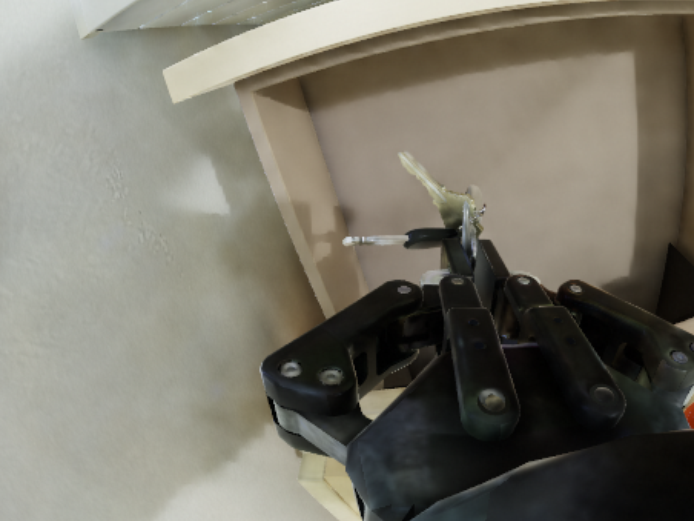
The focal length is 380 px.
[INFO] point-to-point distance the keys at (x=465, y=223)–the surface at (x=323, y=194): 14 cm
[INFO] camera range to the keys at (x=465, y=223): 15 cm
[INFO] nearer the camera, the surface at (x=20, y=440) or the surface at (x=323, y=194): the surface at (x=20, y=440)
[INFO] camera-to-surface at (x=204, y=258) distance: 35 cm
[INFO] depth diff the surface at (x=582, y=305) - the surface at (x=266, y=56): -4 cm
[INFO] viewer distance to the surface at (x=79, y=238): 21 cm
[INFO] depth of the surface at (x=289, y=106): 23 cm
